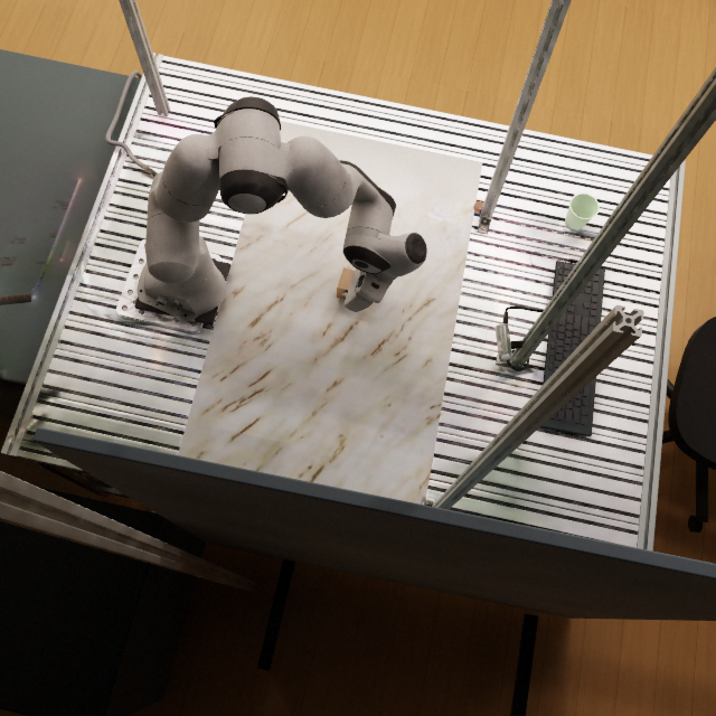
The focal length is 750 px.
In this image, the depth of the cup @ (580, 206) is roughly 204cm.
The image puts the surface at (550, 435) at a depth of 187cm.
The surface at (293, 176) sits 136cm from the camera.
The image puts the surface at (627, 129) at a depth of 306cm.
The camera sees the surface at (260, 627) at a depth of 240cm.
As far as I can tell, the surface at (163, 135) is 211cm from the camera.
